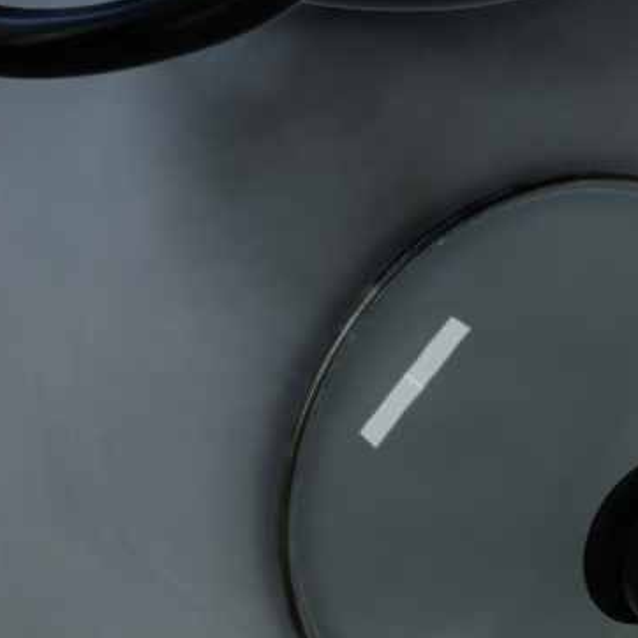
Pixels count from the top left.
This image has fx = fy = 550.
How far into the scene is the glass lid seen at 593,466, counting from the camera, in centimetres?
14.4 cm
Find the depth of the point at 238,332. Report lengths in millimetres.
176 mm
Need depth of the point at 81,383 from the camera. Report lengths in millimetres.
176 mm
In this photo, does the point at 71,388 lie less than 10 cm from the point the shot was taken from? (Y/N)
N
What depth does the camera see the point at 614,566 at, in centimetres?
13.6 cm
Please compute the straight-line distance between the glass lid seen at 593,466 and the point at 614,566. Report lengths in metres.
0.033 m
